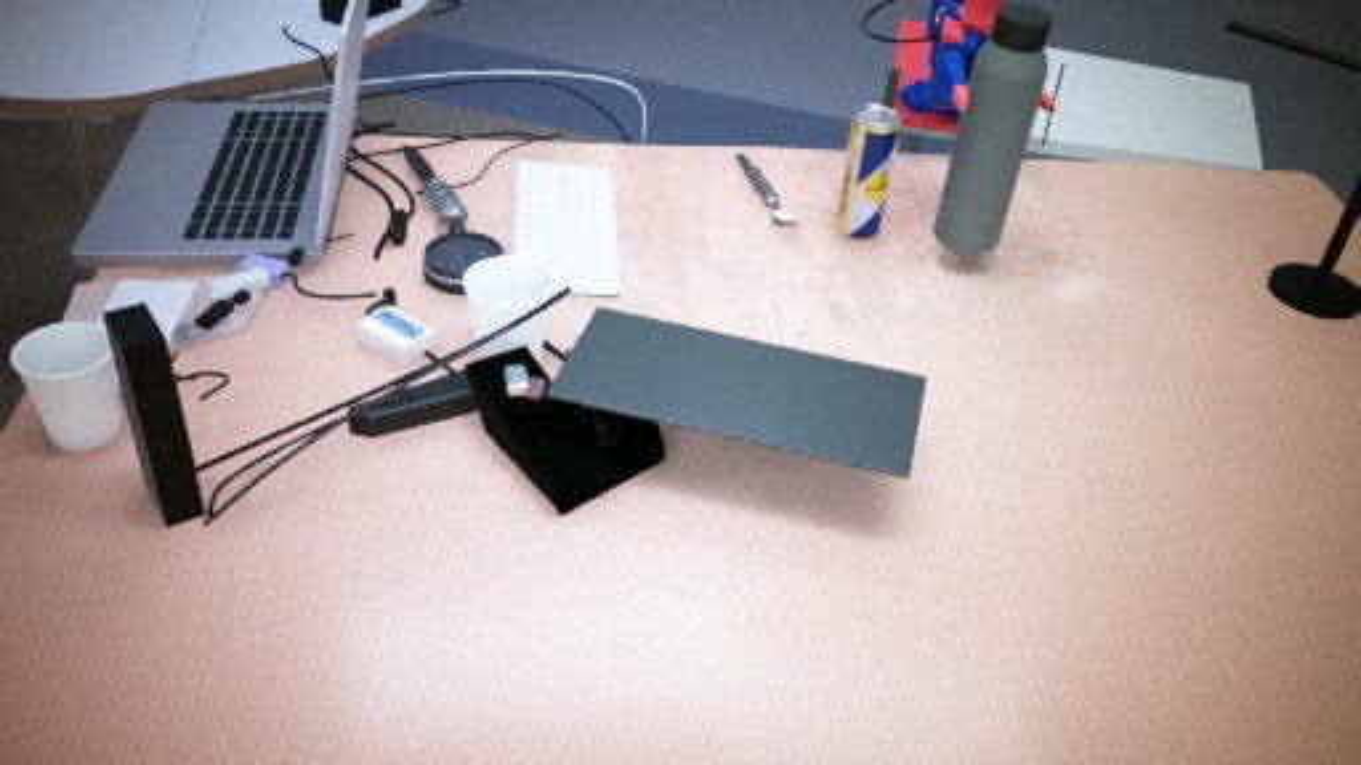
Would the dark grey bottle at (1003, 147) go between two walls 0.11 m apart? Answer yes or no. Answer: Yes.
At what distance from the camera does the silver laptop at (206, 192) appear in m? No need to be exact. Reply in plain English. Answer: 1.3 m or so.
